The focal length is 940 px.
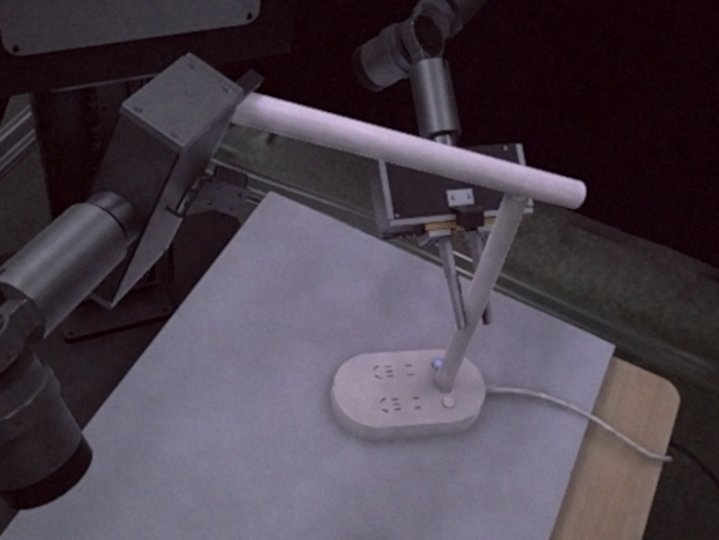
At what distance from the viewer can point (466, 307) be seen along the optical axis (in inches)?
37.73

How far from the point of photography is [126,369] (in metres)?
1.435

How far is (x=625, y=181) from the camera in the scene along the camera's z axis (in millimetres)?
1734

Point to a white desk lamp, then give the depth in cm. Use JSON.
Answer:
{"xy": [429, 405], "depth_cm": 106.1}

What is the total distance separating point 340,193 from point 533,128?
0.573 metres

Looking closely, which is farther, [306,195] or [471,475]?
[306,195]

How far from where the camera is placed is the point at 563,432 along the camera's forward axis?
1.096 m

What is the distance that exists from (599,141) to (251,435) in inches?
37.57

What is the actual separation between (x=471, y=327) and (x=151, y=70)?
40.6cm

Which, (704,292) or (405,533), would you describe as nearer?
(405,533)

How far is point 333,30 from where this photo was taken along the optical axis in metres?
1.782

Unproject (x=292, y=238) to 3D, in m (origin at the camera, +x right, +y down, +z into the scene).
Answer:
(-0.088, -0.041, 1.226)

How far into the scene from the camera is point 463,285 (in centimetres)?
121.6

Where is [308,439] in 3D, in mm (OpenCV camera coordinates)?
(-57, 188, 1048)

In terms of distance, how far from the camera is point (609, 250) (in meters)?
2.183

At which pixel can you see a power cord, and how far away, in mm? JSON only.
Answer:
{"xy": [530, 393], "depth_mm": 1107}

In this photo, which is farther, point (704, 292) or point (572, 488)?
point (704, 292)

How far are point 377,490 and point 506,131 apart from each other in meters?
0.946

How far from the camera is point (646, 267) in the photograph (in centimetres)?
216.4
